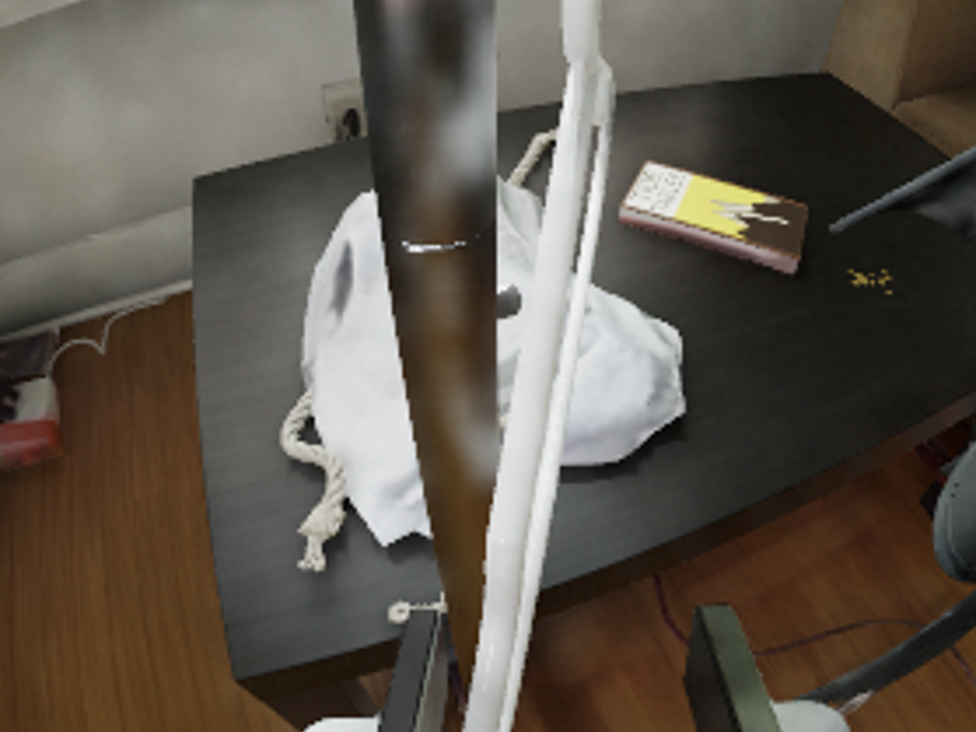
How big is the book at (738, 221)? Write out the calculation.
True span ≈ 17.2 cm
Endpoints: (630, 188), (804, 241)
Apparent span = √((804 − 630)² + (241 − 188)²) = 182 px
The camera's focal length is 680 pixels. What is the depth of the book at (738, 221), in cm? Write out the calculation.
Depth = focal length × true span ÷ apparent span = 680 × 17.2 ÷ 182 = 64.3 cm
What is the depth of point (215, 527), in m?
0.395
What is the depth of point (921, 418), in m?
0.463
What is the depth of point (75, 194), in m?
1.041
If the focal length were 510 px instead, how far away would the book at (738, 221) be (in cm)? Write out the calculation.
Depth = focal length × true span ÷ apparent span = 510 × 17.2 ÷ 182 = 48.2 cm
